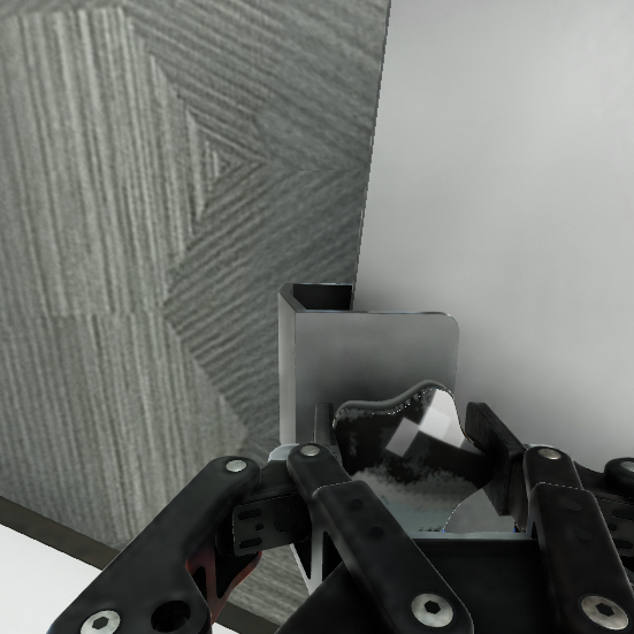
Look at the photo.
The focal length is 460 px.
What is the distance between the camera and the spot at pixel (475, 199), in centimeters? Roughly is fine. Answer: 21 cm.
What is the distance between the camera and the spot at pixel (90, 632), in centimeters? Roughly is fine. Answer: 7 cm.
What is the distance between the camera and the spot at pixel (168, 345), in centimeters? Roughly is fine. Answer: 111 cm.
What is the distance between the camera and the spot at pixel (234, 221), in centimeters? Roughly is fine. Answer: 104 cm.
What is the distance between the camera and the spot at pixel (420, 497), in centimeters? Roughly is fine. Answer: 13 cm.
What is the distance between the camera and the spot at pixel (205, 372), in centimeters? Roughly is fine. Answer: 112 cm.
